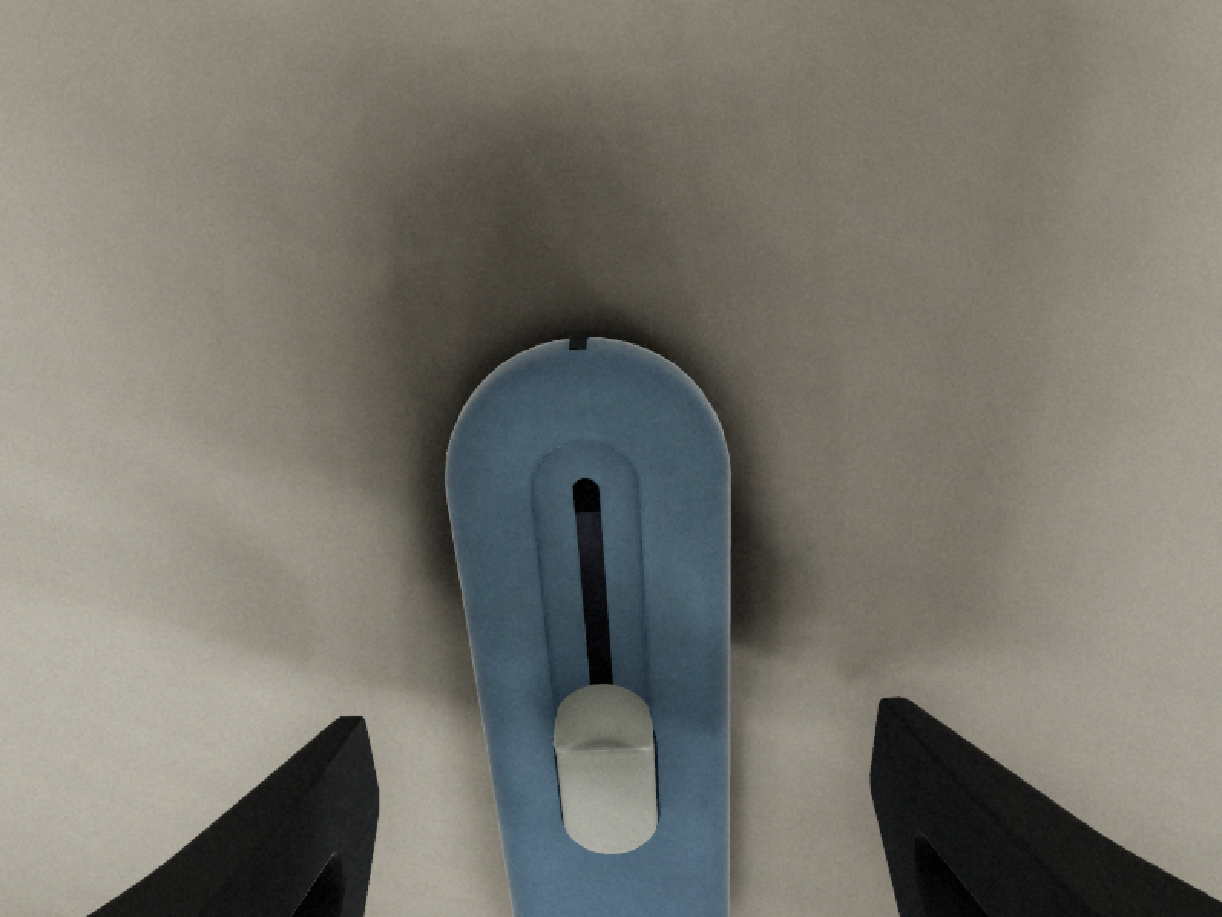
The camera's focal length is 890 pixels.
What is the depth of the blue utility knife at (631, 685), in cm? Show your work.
True size ≈ 2.9 cm
Endpoints: (477, 685), (729, 685)
Apparent size = 729 - 477 = 252 px
Depth = focal length × true size / apparent size = 890 × 2.9 / 252 = 10.2 cm
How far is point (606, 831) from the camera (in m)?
0.108
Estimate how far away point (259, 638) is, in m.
0.116
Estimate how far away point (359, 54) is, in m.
0.086
